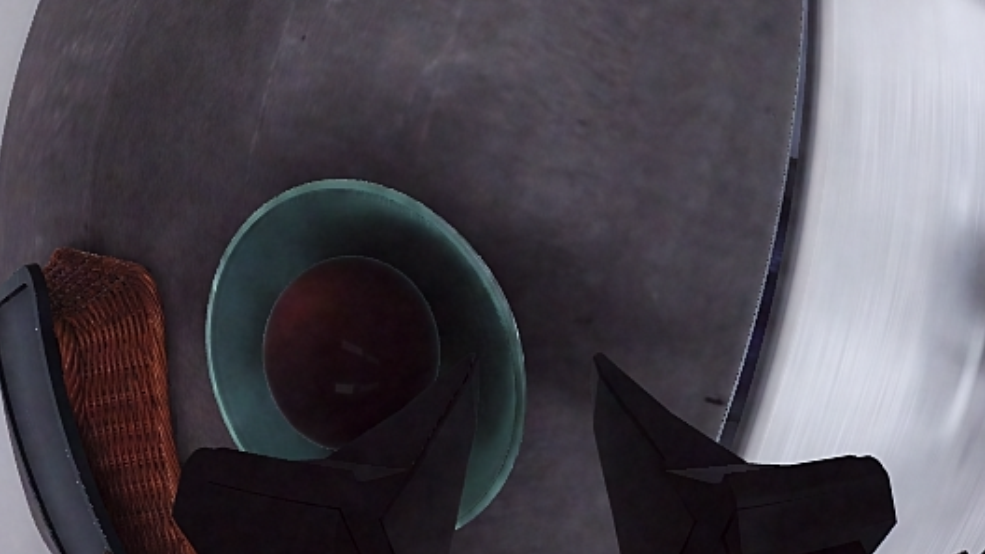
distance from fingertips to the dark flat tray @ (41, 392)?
Approximately 12.2 in
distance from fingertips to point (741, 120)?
Approximately 4.9 in
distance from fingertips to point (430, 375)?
Approximately 1.5 in
